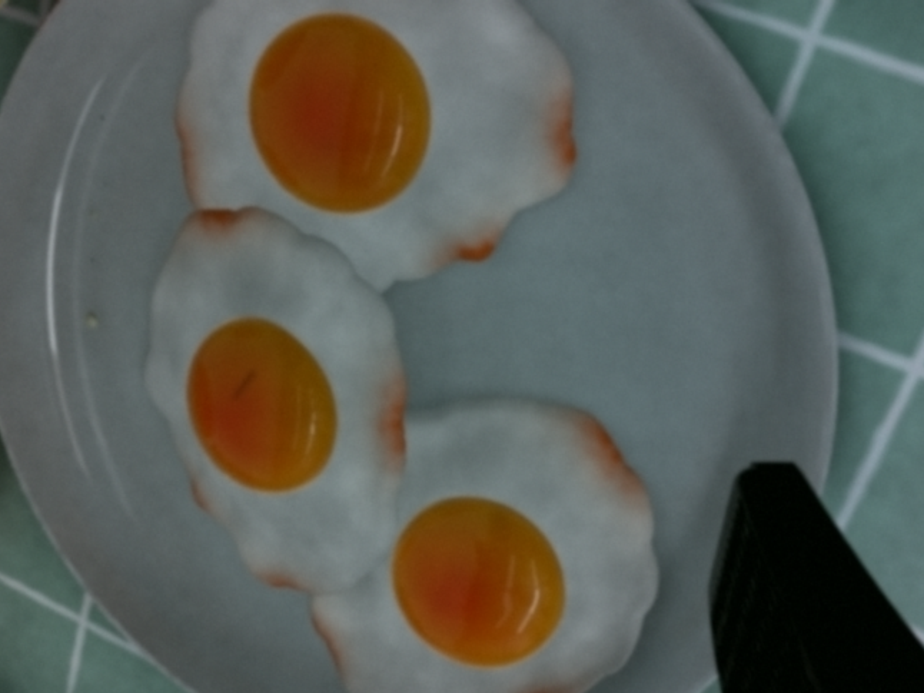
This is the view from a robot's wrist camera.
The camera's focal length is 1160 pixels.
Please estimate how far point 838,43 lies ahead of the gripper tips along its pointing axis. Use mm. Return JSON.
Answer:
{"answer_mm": 107}
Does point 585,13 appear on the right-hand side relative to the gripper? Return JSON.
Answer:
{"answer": true}
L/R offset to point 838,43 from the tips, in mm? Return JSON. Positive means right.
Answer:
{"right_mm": 78}
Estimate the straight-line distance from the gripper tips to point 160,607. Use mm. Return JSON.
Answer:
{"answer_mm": 163}
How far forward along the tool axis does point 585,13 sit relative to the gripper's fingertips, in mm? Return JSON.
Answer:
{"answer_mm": 117}
